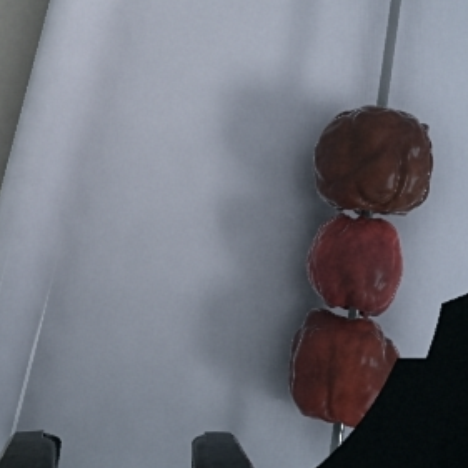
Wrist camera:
the dark red date at x=372, y=152 width: 27 mm
the dark red date at x=372, y=152 depth (from camera): 175 mm
